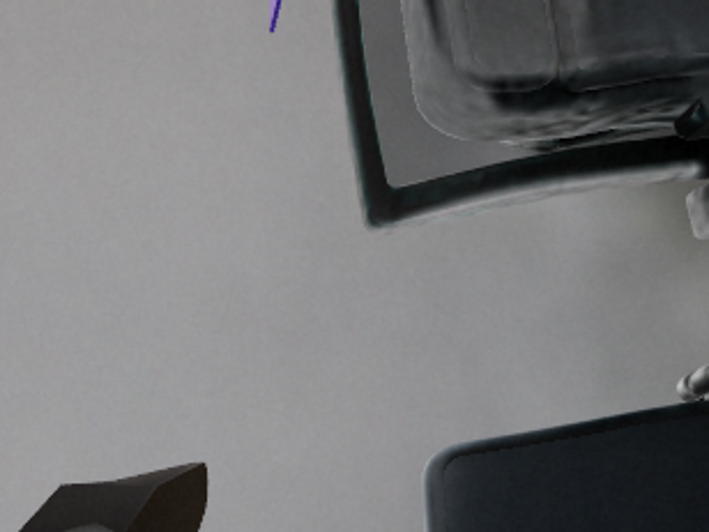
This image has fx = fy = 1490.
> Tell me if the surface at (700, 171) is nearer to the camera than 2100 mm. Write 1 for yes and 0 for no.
1
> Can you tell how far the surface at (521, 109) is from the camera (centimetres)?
123.2 cm
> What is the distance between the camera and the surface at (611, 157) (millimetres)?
1279 mm
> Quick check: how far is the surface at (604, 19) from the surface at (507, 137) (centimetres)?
14.1 cm
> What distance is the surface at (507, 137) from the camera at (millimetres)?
1292 mm
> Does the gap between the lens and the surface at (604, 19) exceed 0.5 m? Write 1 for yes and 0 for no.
1
